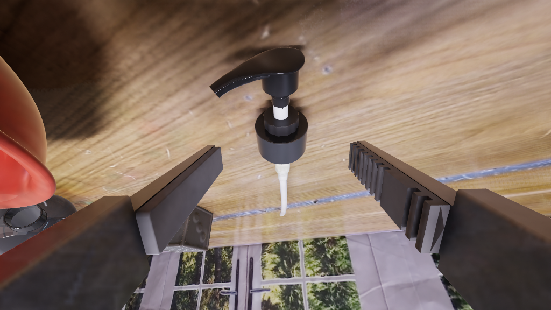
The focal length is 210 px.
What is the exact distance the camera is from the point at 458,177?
0.21 metres

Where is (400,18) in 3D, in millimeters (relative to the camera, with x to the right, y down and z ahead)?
(51, -55, 84)

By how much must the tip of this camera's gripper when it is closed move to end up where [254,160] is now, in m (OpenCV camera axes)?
(-0.023, 0.004, 0.085)

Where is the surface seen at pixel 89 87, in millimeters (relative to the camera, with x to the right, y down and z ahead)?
(-101, -37, 112)

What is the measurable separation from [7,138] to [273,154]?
96 mm

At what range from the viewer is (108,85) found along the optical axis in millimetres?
111

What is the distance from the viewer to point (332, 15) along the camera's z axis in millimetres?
83

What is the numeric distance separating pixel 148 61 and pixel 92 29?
2.2cm

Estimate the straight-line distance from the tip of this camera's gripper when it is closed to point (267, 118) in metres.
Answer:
0.03

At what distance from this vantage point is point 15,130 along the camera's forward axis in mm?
72

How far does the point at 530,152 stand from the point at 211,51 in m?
0.26

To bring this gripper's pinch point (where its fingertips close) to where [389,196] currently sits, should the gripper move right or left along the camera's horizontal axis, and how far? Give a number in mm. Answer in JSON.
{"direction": "right", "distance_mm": 28}

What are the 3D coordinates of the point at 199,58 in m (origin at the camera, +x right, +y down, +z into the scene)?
(-0.036, -0.046, 0.098)

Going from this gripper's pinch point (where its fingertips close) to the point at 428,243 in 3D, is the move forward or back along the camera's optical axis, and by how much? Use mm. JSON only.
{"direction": "back", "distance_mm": 51}

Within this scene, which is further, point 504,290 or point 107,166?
point 107,166

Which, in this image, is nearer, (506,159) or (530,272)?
(530,272)

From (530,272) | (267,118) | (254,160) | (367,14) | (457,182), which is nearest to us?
(530,272)

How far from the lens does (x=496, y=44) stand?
0.09m

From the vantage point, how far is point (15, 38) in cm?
8.9

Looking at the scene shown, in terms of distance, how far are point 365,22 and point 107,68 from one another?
0.401ft

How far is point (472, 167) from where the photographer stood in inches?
7.68

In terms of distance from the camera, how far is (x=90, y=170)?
0.643ft

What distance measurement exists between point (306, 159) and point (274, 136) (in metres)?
0.08

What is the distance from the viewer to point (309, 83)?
0.11 meters

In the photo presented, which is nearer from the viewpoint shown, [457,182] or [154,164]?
[154,164]

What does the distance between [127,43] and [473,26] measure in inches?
5.87

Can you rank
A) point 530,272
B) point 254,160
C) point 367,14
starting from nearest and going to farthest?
point 530,272 → point 367,14 → point 254,160
